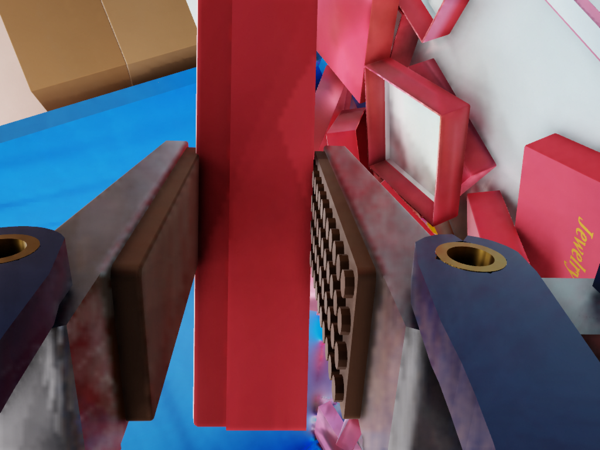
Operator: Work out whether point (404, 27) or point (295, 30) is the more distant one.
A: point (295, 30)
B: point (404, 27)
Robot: B: point (404, 27)
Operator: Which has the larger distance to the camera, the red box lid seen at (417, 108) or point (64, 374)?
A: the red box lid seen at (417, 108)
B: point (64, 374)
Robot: A: the red box lid seen at (417, 108)
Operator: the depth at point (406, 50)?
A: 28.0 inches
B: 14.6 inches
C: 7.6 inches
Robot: B: 14.6 inches
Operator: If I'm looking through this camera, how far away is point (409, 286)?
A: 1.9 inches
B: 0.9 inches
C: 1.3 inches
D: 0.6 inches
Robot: A: 1.9 inches
